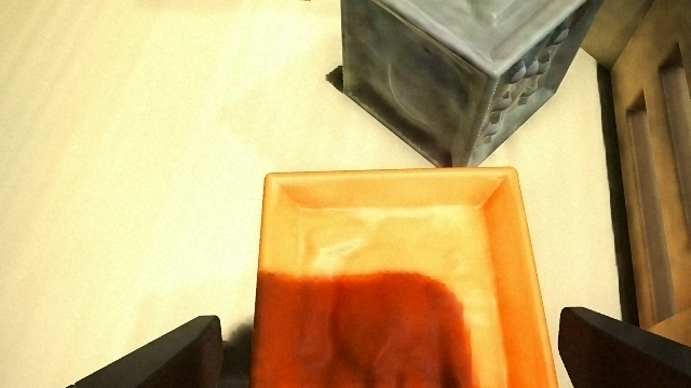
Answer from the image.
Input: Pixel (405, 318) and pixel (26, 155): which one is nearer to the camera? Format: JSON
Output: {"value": "pixel (405, 318)"}
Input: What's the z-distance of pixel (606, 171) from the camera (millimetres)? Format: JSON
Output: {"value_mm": 169}
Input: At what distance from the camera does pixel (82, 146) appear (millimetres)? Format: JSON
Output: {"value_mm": 179}
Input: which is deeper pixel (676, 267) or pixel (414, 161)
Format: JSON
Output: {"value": "pixel (414, 161)"}
